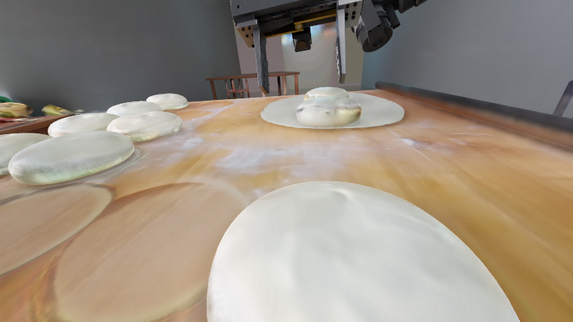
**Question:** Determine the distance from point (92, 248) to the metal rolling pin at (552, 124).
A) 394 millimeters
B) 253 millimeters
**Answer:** A)

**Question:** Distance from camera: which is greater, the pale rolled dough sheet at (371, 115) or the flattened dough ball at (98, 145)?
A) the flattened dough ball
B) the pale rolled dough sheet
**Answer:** B)

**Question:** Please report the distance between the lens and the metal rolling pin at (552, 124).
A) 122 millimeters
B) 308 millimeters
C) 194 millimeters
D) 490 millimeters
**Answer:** C)

